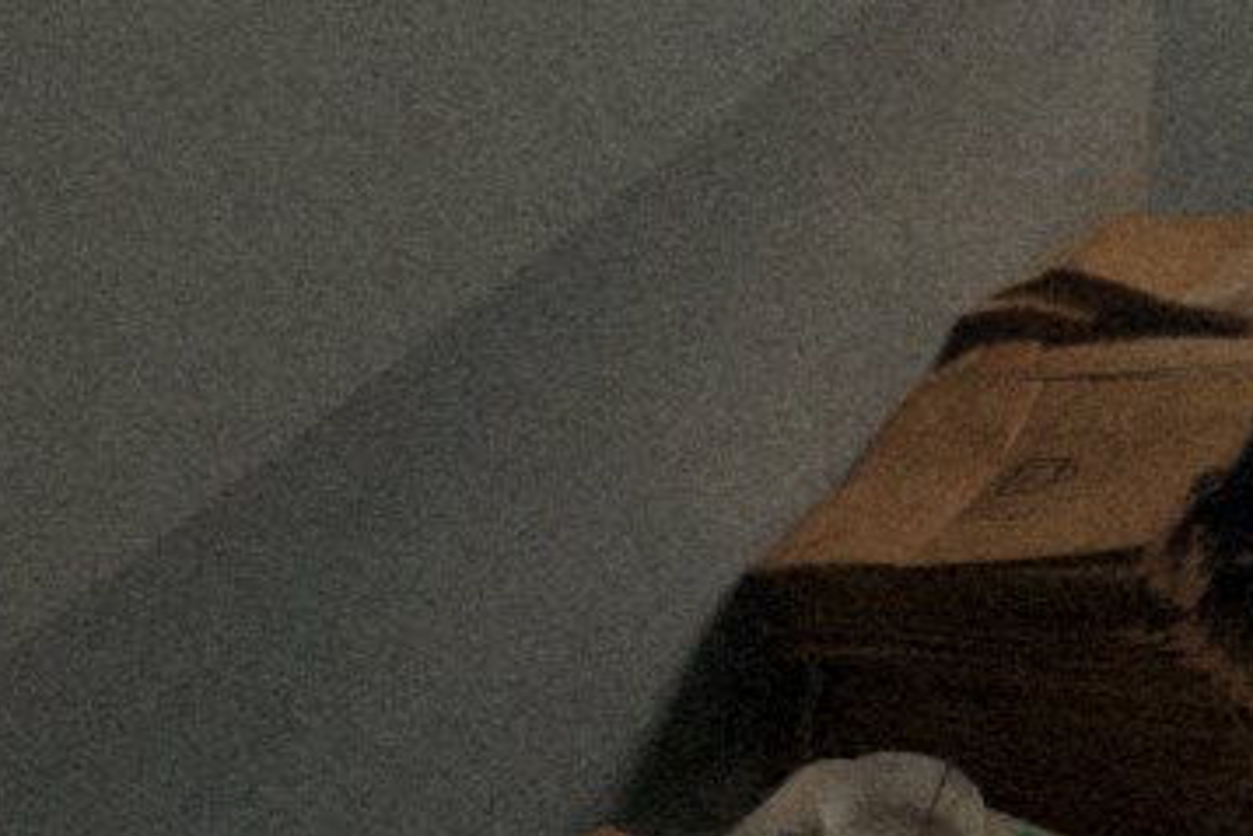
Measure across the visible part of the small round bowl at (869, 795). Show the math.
True size ≈ 11.8 cm
Edges: (819, 825), (980, 825)
Apparent size = 980 − 819 = 161 px
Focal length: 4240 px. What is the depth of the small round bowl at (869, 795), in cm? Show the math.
Depth = focal length × true size ÷ apparent size = 4240 × 11.8 ÷ 161 = 310.8 cm
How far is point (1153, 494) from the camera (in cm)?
324.8
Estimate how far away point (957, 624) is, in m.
3.319
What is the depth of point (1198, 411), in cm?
335.1
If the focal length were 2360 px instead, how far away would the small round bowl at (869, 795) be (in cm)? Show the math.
Depth = focal length × true size ÷ apparent size = 2360 × 11.8 ÷ 161 = 173.0 cm
